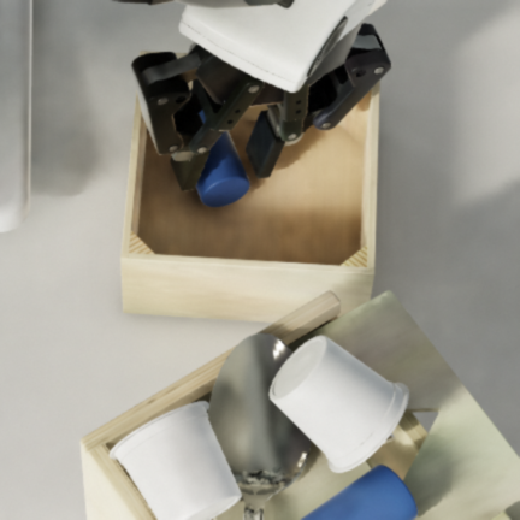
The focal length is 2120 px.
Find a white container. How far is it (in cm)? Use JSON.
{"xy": [169, 454], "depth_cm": 92.4}
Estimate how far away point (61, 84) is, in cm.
122.5
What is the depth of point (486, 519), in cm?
94.7
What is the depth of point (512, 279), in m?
1.150
